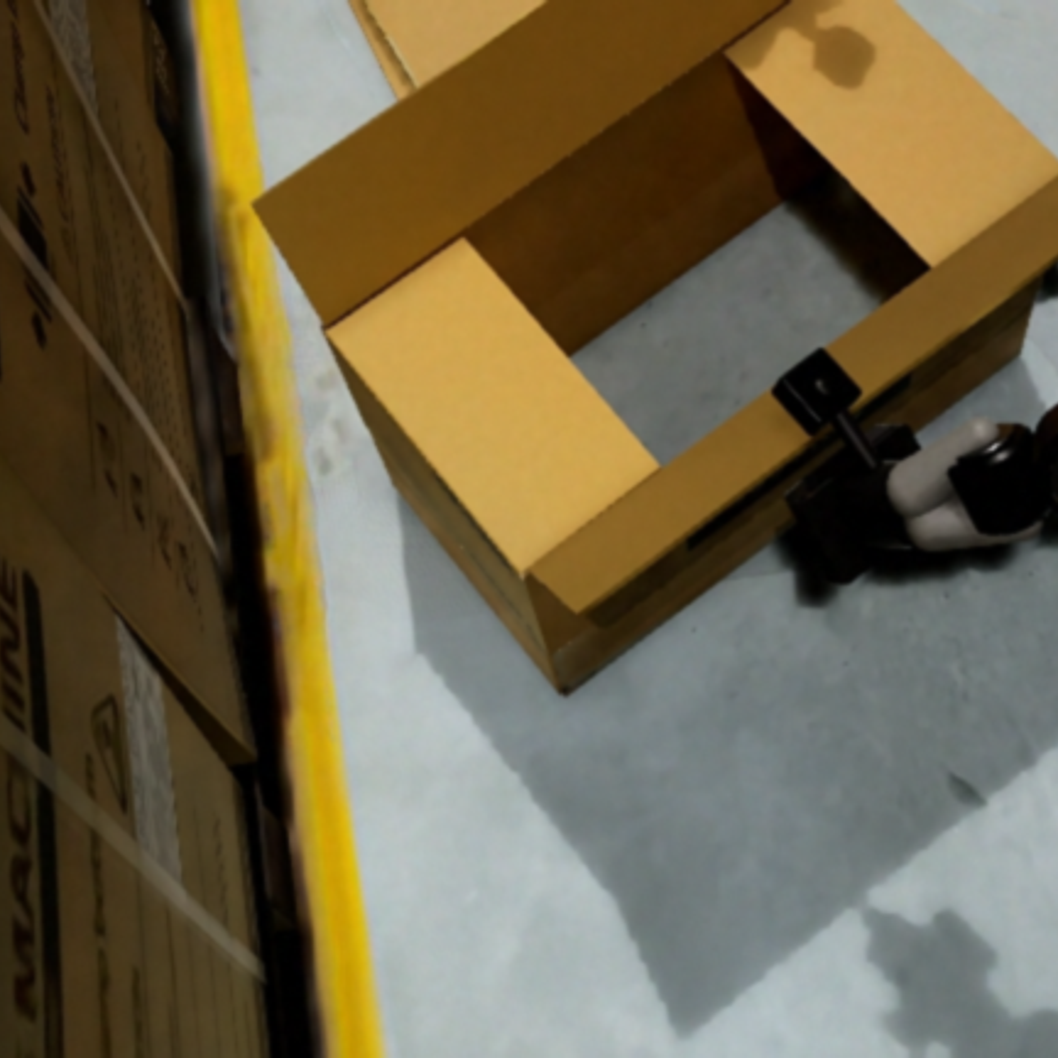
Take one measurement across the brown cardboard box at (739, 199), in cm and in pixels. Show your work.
Real size ≈ 56.4 cm
Edge pixels: (384, 467), (942, 47)
Size in pixels = √((942 - 384)² + (467 - 47)²) = 698 px
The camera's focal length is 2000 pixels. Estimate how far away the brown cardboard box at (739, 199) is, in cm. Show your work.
Depth = focal length · real size / size in pixels = 2000 · 56.4 / 698 = 161.6 cm
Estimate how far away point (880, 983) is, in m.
1.669
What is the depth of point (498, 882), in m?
1.733
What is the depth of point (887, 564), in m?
1.799
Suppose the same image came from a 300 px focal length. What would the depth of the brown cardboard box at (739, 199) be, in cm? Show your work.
Depth = focal length · real size / size in pixels = 300 · 56.4 / 698 = 24.2 cm
